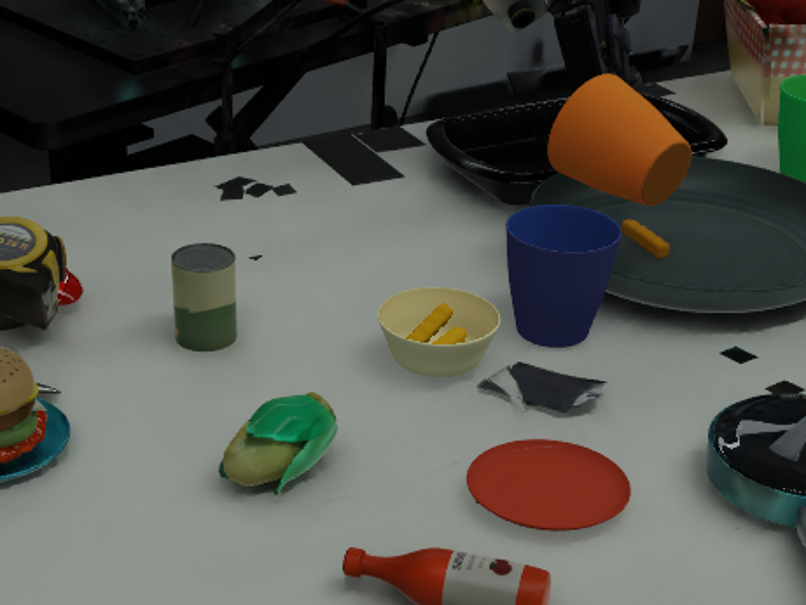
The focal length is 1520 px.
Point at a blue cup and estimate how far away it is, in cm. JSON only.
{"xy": [563, 236], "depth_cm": 106.9}
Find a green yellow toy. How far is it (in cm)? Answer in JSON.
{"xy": [284, 448], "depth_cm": 88.6}
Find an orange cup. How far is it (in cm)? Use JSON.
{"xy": [607, 144], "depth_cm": 105.8}
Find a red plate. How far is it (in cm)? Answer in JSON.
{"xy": [502, 471], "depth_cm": 91.5}
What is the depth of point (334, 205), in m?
1.248
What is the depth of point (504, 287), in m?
1.129
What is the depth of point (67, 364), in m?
1.023
